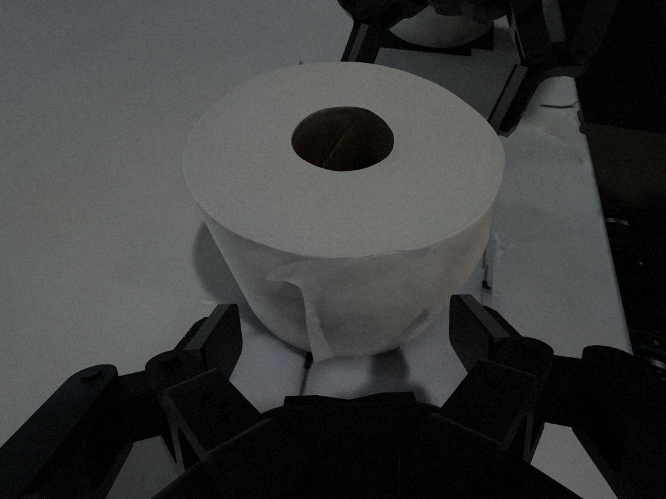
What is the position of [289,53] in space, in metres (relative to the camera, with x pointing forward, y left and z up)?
(0.398, 0.048, 0.216)

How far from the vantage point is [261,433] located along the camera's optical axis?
64 mm

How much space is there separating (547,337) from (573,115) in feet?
0.747

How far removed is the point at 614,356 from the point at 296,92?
0.163 m

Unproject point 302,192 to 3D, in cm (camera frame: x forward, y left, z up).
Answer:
(14.0, 1.2, 2.2)

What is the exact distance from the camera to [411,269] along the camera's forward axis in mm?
134

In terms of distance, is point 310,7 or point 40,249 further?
point 310,7

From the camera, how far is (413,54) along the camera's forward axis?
392 millimetres

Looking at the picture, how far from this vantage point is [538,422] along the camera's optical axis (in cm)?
9.9

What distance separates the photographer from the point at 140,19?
0.451 m

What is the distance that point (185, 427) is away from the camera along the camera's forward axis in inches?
2.83

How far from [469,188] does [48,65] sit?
47.5cm

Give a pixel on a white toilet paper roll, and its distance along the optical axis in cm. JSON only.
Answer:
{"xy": [284, 159], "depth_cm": 15.1}

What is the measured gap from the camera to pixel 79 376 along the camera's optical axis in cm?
9.4

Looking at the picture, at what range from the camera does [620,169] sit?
1324 millimetres

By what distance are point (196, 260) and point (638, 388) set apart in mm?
232

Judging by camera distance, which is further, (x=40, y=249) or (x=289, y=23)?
(x=289, y=23)

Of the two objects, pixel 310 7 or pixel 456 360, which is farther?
pixel 310 7
